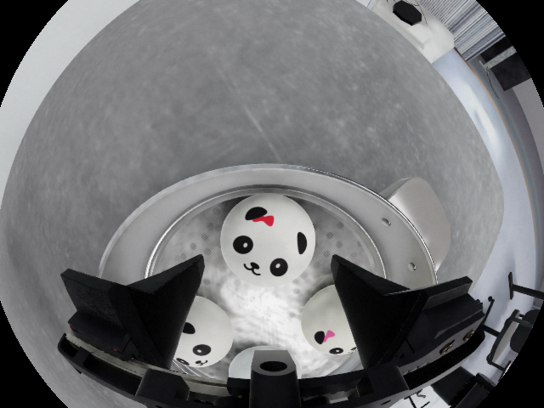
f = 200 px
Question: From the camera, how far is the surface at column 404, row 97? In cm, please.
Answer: 17.9cm

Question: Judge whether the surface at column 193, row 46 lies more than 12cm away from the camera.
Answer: yep

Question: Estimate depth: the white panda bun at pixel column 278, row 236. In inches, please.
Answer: 4.5in

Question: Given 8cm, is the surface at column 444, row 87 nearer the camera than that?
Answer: nope

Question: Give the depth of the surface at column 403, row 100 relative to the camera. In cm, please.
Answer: 17.9cm

